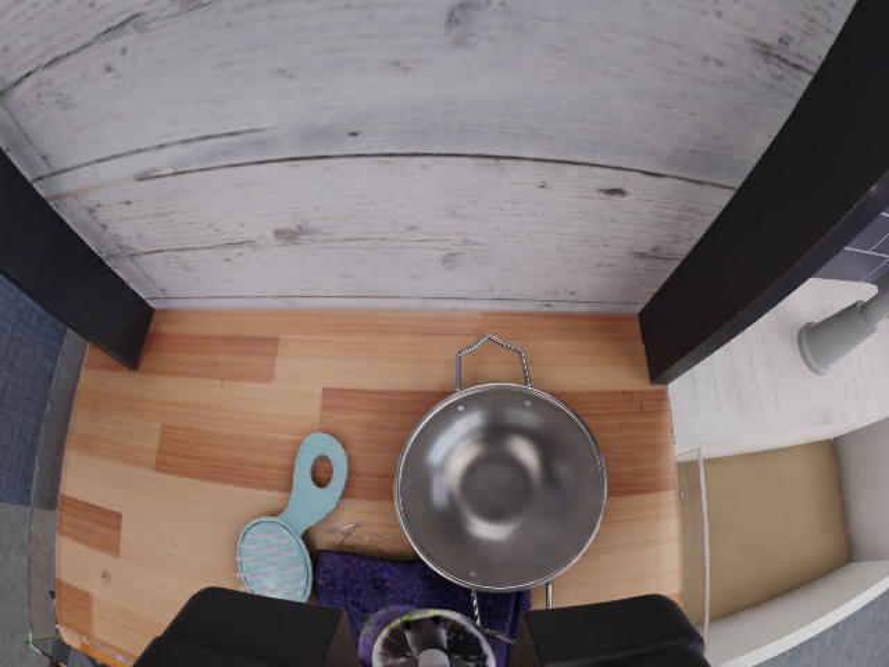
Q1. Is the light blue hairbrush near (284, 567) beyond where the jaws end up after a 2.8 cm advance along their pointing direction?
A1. Yes.

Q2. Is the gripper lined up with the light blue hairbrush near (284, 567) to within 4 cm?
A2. No.

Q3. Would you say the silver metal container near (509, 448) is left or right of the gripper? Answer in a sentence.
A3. With the gripper as reference, the silver metal container near (509, 448) sits to the right.

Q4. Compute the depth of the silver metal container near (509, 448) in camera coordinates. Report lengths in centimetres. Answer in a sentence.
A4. The depth of the silver metal container near (509, 448) is 21 cm.

